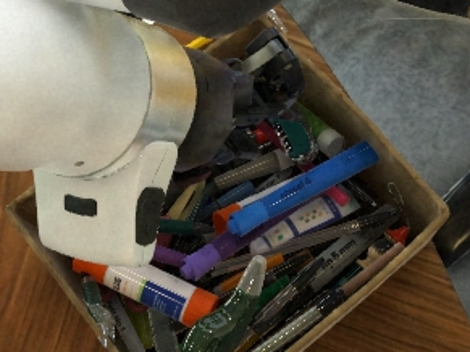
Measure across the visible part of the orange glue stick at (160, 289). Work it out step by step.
Actual size ≈ 2.7 cm
Edges: (151, 308), (169, 273)
Size in the image = √((169 - 151)² + (308 - 273)²) = 39 px
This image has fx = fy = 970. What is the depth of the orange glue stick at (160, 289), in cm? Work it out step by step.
Depth = focal length × actual size / size in the image = 970 × 2.7 / 39 = 67.2 cm
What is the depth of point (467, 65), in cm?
126.6
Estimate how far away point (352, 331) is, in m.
0.724
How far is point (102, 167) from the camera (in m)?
0.478
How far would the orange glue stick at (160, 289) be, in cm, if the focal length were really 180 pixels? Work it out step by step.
Depth = focal length × actual size / size in the image = 180 × 2.7 / 39 = 12.5 cm
